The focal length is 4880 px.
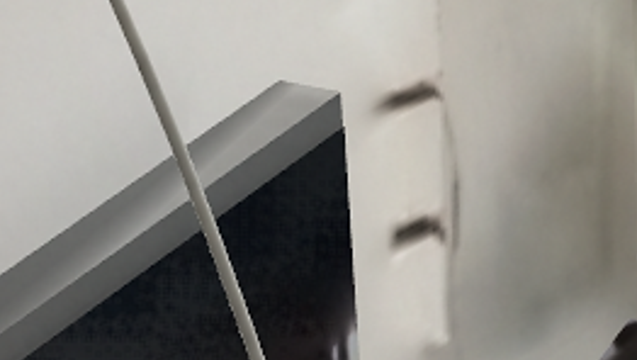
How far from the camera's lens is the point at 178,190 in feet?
7.924

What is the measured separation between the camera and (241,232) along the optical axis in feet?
7.987

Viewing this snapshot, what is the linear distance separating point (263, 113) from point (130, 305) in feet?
0.522

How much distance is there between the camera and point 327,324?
250.6 centimetres

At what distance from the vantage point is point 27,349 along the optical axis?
2324mm

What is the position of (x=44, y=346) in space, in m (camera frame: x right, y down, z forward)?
(-0.130, 0.079, 2.323)

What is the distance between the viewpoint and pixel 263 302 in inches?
96.80

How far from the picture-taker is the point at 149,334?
2.387 m

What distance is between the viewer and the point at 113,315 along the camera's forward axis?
92.98 inches

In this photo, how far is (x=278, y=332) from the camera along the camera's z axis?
247.3 cm

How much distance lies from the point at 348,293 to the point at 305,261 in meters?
0.045

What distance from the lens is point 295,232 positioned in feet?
8.106

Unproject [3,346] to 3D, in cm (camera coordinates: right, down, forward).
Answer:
(-14.9, 7.9, 230.9)

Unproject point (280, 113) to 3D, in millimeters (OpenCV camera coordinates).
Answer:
(-19, -34, 2479)
